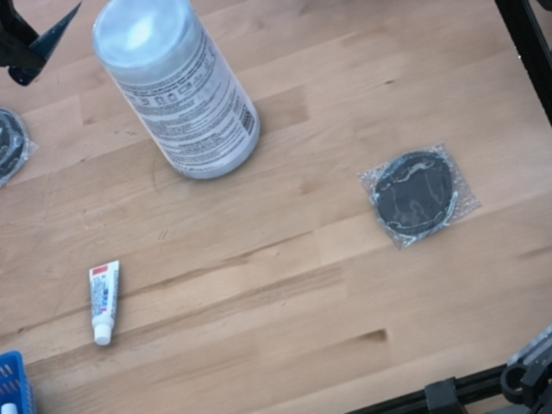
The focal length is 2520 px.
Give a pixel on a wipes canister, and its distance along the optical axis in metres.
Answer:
[204, 116], 2.587 metres

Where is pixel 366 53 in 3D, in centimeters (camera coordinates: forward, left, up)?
(268.9, -9.7, 16.3)

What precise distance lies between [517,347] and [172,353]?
0.364 metres

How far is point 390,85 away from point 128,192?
304 millimetres

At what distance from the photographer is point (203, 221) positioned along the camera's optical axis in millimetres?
2644

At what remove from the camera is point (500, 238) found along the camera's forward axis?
250.3cm

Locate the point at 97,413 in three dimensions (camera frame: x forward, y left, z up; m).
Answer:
(2.558, 0.181, -0.210)

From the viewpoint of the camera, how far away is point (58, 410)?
257.7cm

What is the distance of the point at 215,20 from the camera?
2.789 m

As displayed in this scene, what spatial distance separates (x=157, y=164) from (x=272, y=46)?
0.597 feet

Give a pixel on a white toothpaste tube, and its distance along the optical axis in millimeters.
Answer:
(99,297), 2617 millimeters

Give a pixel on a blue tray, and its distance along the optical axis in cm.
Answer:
[23,403], 252.1 cm

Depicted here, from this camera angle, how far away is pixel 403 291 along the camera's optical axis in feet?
8.234

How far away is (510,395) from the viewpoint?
2.157m

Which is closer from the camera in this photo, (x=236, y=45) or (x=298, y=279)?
(x=298, y=279)

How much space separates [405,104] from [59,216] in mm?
395

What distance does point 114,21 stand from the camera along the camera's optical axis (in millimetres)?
2554

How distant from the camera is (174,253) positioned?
263.4 cm
